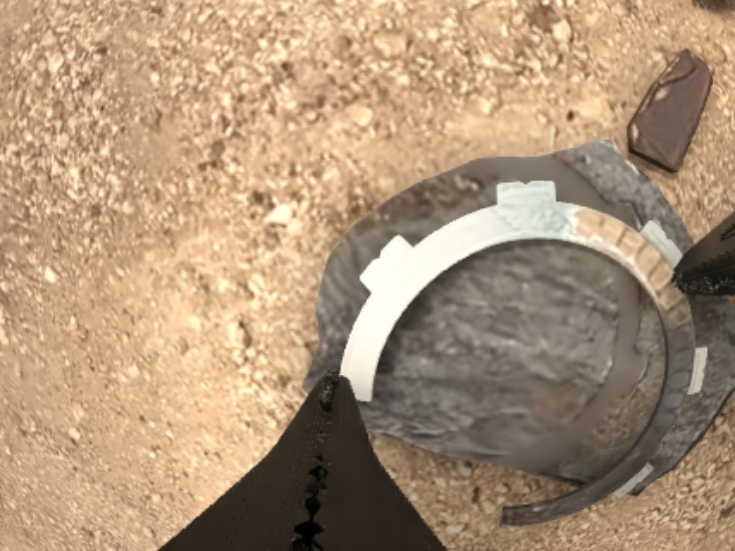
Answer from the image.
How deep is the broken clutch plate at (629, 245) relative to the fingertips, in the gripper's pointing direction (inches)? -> 0.5 inches.
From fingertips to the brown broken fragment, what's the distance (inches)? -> 5.3 inches.
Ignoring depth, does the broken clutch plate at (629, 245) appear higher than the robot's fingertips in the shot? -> Yes.
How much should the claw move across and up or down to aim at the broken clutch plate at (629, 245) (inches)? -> Right 3.0 inches and up 1.3 inches.
